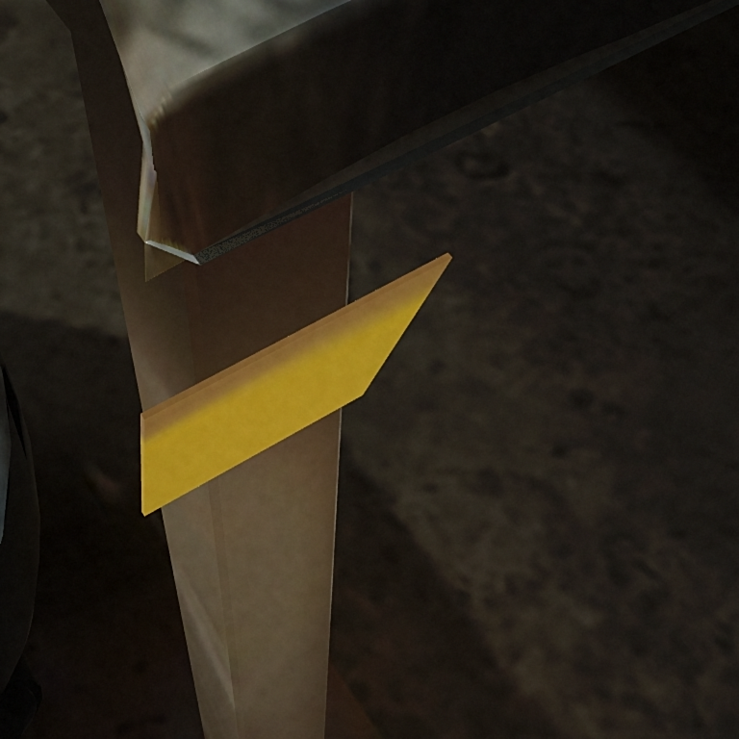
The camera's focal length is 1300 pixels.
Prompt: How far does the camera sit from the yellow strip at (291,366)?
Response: Its depth is about 27 cm.

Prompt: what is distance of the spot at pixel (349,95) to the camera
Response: It's 27 cm away.

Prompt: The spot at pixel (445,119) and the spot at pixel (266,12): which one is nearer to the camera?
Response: I'd say the spot at pixel (266,12).

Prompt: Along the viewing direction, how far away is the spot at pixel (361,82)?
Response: I'd say 26 cm.

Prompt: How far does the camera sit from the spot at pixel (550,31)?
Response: About 29 cm.

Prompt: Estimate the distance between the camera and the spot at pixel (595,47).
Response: I'd estimate 31 cm.

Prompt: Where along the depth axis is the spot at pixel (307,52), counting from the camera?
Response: Somewhere near 25 cm.

